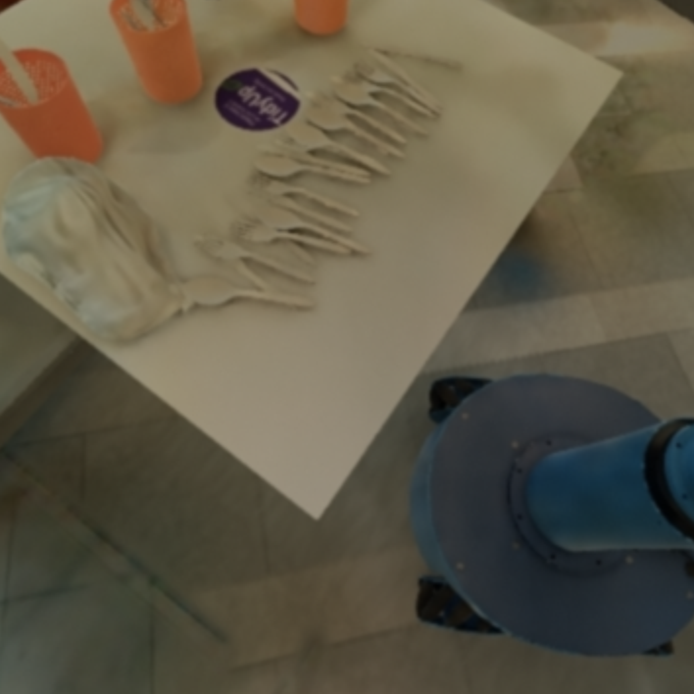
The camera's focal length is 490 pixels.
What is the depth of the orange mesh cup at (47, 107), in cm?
53.5
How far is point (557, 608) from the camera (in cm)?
89.4
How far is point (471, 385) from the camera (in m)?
1.19
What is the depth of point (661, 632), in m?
0.89
